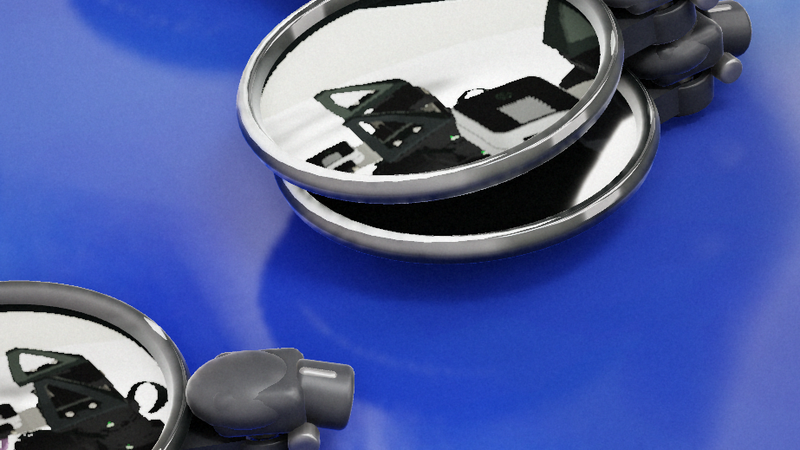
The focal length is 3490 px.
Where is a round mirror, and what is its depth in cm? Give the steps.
Location: (426, 120)
Edges: (237, 118), (691, 28)
Apparent span = √((691 - 237)² + (118 - 28)²) = 463 px
Actual span ≈ 9.8 cm
Depth = focal length · actual span / apparent span = 3490 · 9.8 / 463 = 73.9 cm
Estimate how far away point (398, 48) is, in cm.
72.4
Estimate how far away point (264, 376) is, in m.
0.653
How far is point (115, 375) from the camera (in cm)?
66.7
